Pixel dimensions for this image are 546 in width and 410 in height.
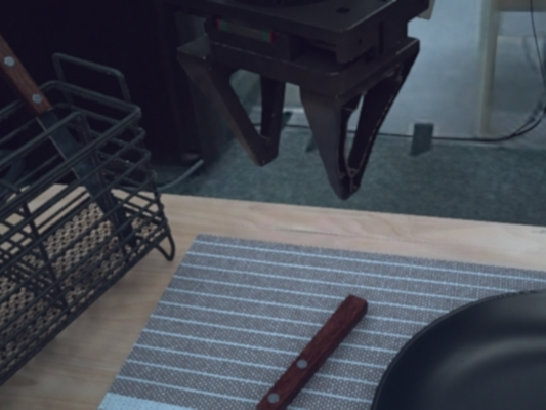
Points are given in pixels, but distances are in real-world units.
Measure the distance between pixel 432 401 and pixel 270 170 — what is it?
1.411 meters

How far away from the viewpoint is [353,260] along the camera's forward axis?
1.596 ft

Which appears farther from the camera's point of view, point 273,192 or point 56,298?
point 273,192

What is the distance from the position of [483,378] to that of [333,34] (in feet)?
0.732

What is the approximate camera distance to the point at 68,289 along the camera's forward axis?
16.61 inches

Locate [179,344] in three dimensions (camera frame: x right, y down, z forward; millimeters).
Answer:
(-58, 87, 443)

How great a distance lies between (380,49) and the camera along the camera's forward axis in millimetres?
277

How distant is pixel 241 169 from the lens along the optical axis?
178.7cm

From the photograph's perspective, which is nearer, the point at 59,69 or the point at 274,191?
the point at 59,69

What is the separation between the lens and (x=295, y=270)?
0.485 metres

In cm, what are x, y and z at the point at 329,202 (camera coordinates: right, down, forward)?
(13.1, -0.6, 164.0)

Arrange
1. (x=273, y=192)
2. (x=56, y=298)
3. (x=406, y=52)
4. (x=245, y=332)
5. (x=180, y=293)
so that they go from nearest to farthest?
(x=406, y=52), (x=56, y=298), (x=245, y=332), (x=180, y=293), (x=273, y=192)

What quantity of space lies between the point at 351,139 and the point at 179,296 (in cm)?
140.9

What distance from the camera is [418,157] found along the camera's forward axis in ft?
5.728

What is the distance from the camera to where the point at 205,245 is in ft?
1.695

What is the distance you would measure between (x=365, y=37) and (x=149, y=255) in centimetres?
30.2

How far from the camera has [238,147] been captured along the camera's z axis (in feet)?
6.144

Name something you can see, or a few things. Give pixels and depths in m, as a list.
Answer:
- knife (340, 327): 0.424 m
- black wire cutlery basket (46, 180): 0.380 m
